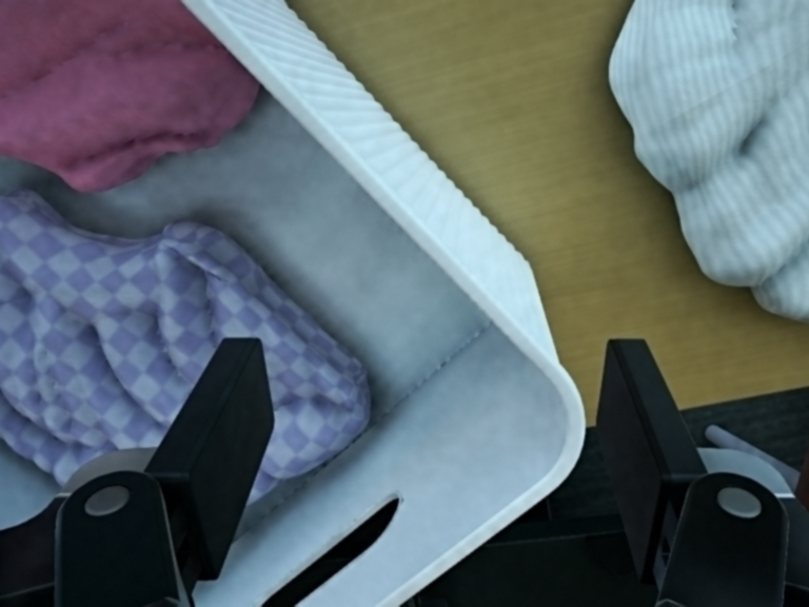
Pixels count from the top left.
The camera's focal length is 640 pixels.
Relative to the gripper, the surface at x=407, y=548 is on the left.
Relative to the gripper, the surface at x=514, y=129 is on the right.
Relative to the gripper, the surface at x=413, y=158 is on the left.
Measured from the camera, the surface at x=413, y=158 is 27.0 centimetres away.
In the wrist camera frame, the gripper points at the surface at x=407, y=548 by going down.
